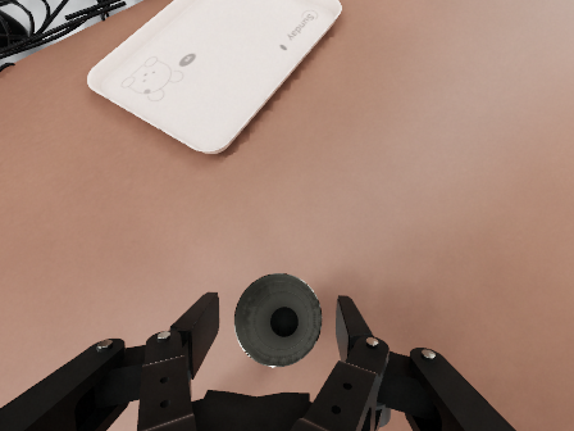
<question>Does the point at x=527, y=222 or the metal jigger at pixel x=276, y=330 sit farther from the camera?</question>
<answer>Probably the point at x=527, y=222.</answer>
<question>How far back from the lens is the point at x=213, y=376? Answer in inches.</question>
<answer>Around 9.6 in.</answer>
<question>How far off is the metal jigger at pixel x=276, y=330 from the white rectangular tray at pixel x=256, y=25? Answer in inches.</question>
<answer>Straight line: 16.2 in.</answer>
<question>Based on this photo, what's the distance between the point at x=527, y=222 and the point at x=352, y=84? Answer in inches.</question>
<answer>Approximately 10.0 in.</answer>
<question>Is the white rectangular tray at pixel x=256, y=25 further back in the scene than the point at x=191, y=318? True or false?</question>
<answer>true</answer>
<question>Which is the closer of the two, the point at x=492, y=253 or the point at x=352, y=84?</question>
<answer>That would be the point at x=492, y=253.</answer>
<question>Which one is deeper in the image, the point at x=385, y=107 or the point at x=160, y=353?</question>
<answer>the point at x=385, y=107</answer>
<question>If you measured straight from the point at x=191, y=318 to the point at x=160, y=353 with a ruler, what would you get? Answer in inches.</question>
<answer>My estimate is 1.0 in.</answer>
